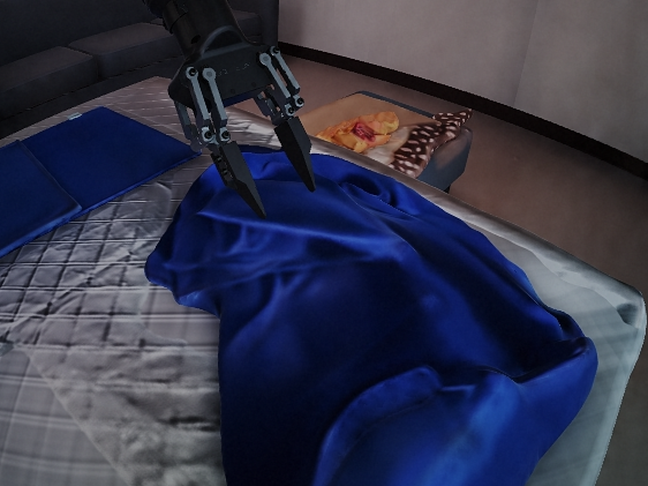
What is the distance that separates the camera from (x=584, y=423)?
0.30 m

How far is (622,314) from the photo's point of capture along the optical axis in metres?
0.39

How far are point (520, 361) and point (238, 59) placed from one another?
327mm

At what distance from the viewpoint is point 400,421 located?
25.5 centimetres

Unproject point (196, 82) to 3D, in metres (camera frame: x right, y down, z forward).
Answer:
(-0.088, -0.109, 0.286)

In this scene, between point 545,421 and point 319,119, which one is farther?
point 319,119

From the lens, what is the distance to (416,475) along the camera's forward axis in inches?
8.04

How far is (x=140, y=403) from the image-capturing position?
31.0 cm

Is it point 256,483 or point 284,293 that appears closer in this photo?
point 256,483

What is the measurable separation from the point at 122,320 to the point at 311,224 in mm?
189

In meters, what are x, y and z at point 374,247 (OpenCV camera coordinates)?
(0.038, 0.004, 0.340)

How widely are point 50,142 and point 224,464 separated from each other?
0.59 metres

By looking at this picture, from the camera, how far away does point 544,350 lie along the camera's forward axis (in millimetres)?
339

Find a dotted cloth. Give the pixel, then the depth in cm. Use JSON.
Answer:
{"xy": [415, 163], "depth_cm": 138.9}

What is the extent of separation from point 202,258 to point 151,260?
0.06 m

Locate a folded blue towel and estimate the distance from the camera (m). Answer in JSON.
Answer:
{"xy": [16, 210], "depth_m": 0.458}

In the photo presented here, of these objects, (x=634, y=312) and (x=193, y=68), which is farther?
(x=634, y=312)

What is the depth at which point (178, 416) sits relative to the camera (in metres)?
0.30

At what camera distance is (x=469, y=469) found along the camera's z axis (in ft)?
0.68
